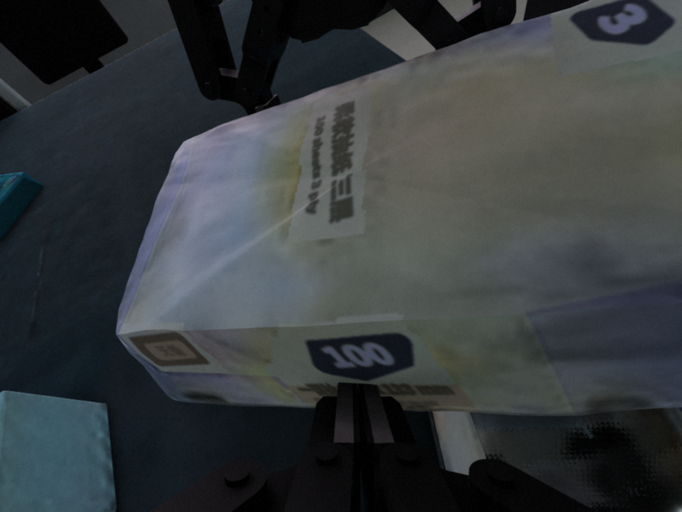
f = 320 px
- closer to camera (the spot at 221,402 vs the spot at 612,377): The spot at 612,377
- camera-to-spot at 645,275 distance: 3 inches
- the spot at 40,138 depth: 20 inches
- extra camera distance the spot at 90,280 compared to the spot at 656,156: 9 inches
